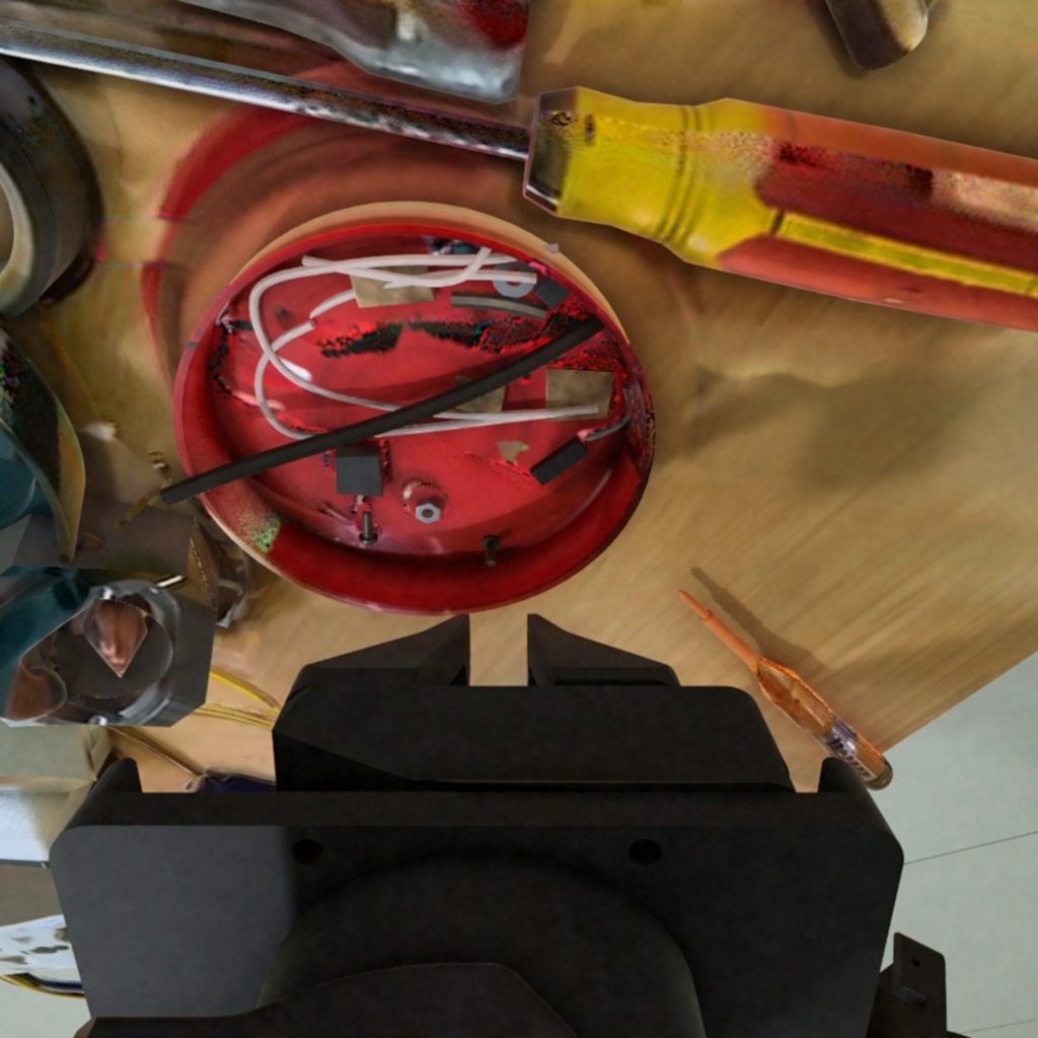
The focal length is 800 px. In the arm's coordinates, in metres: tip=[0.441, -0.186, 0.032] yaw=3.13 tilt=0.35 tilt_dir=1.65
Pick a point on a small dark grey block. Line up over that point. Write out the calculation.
Small dark grey block: pixel (552, 465)
Going straight down, the gripper lands at: (496, 531)
Error right in the image ≈ 0.015 m
Error up in the image ≈ 0.025 m
Image right, in the arm's axes = (cos(yaw), sin(yaw)) = (cos(3.13), sin(3.13)) = (-1.000, 0.012)
Image up, in the arm's axes = (-sin(yaw), cos(yaw)) = (-0.012, -1.000)
Move = error right × image right + error up × image up = 0.015 × (-1.000, 0.012) + 0.025 × (-0.012, -1.000) = (-0.015, -0.025) m
New position = tip + move = (0.441, -0.186) + (-0.015, -0.025) = (0.426, -0.211) m
Length of the move = √((-0.015)² + (-0.025)²) = 0.029 m
Lined up to begin with (within 0.02 m)? 0.029 ≥ 0.02, so no
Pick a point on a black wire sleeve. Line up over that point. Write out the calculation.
Black wire sleeve: pixel (307, 445)
Going straight down, the gripper lands at: (496, 531)
Error right in the image ≈ -0.044 m
Error up in the image ≈ 0.041 m
Image right, in the arm's axes = (cos(yaw), sin(yaw)) = (cos(3.13), sin(3.13)) = (-1.000, 0.012)
Image up, in the arm's axes = (-sin(yaw), cos(yaw)) = (-0.012, -1.000)
Move = error right × image right + error up × image up = -0.044 × (-1.000, 0.012) + 0.041 × (-0.012, -1.000) = (0.044, -0.042) m
New position = tip + move = (0.441, -0.186) + (0.044, -0.042) = (0.485, -0.228) m
Length of the move = √(0.044² + (-0.042)²) = 0.061 m
Lined up to begin with (within 0.02 m)? 0.061 ≥ 0.02, so no
